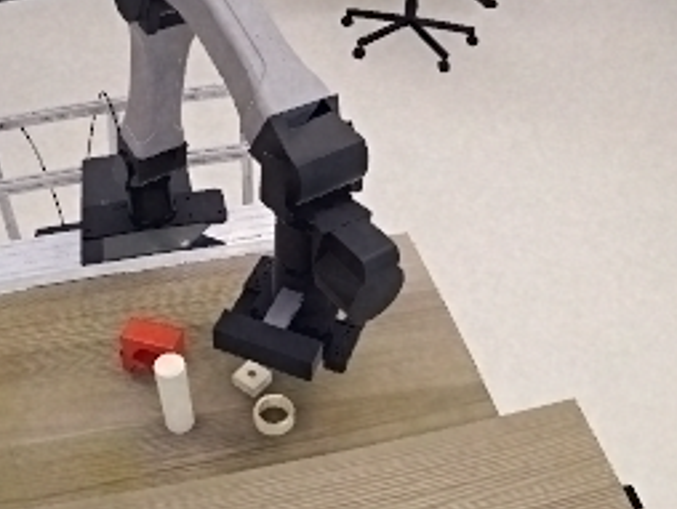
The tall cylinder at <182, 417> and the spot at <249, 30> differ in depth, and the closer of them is the spot at <249, 30>.
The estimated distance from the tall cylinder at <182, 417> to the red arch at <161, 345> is 3 in.
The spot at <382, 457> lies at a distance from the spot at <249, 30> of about 14 in.
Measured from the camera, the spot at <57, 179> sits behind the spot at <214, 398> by 12 in.
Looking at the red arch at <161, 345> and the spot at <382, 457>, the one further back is the red arch at <161, 345>.
